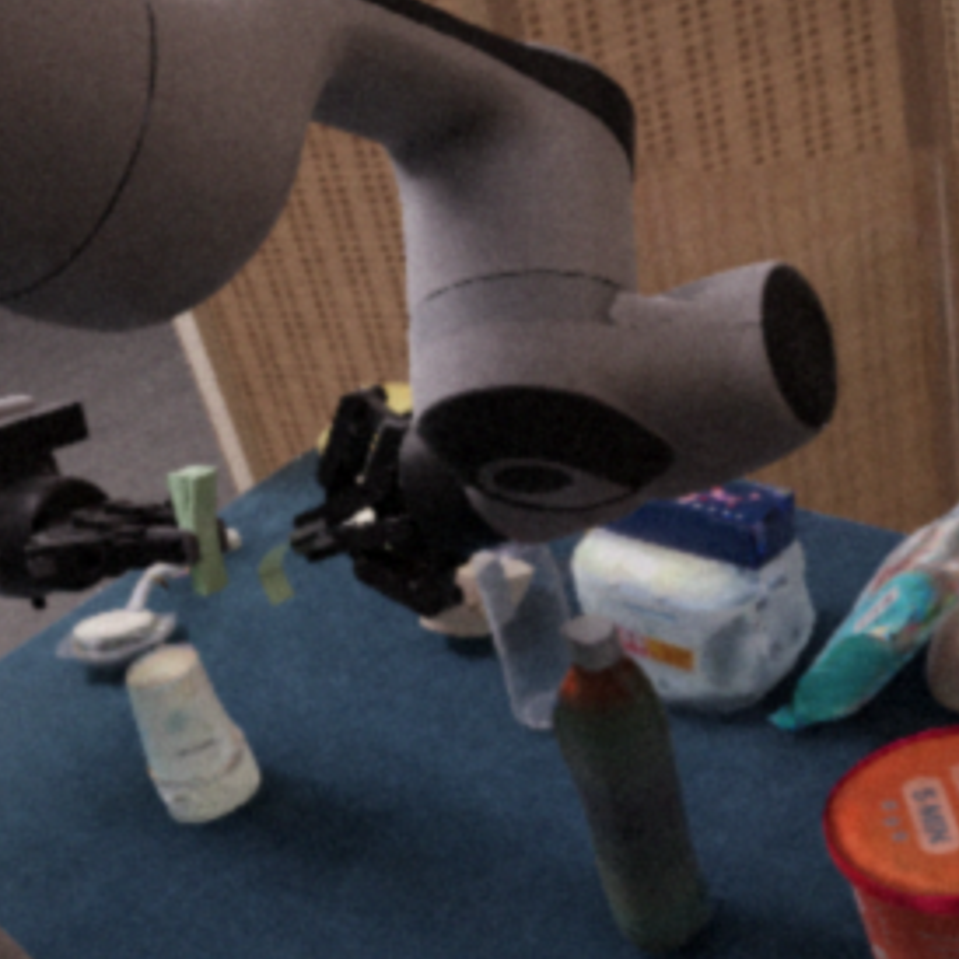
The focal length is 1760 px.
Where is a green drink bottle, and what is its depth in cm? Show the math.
Pixel: (617, 789)
Edge pixels: (585, 818), (681, 787)
Span in the image = √((681 − 585)² + (818 − 787)²) = 101 px
Real span ≈ 6.0 cm
Depth = focal length × real span / span in the image = 1760 × 6.0 / 101 = 104.6 cm
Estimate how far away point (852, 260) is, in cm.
208.6
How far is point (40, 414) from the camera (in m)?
1.132
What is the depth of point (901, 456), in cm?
224.1
